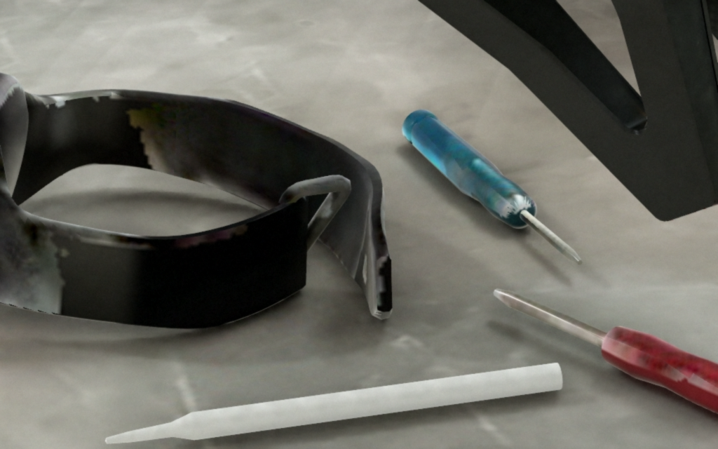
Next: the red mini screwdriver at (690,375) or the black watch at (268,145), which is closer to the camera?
the red mini screwdriver
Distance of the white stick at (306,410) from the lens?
37.3 centimeters
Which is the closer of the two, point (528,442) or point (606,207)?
point (528,442)
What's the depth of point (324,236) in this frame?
44.0 centimeters
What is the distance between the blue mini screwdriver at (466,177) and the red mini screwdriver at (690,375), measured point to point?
9.6 centimeters
